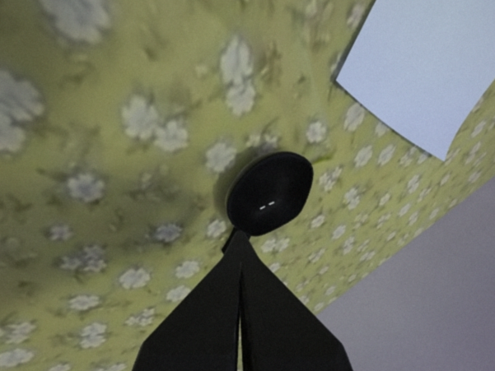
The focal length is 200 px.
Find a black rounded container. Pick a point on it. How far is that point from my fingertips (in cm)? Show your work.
Where the fingertips would meet: pixel (240, 240), depth ≈ 11.6 cm
Black rounded container: pixel (268, 177), depth ≈ 15.8 cm
Ahead = object depth − fingertip depth = 15.8 − 11.6 = 4.2 cm
Right of the fingertips ≈ 2.3 cm
Down from the fingertips ≈ -4.2 cm
Straight-line distance = √(ahead² + right² + down²) = √(4.2² + 2.3² + (-4.2)²) = 6.4 cm
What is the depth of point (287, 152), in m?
0.128
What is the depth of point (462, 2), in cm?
14.7
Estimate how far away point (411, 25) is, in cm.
14.0
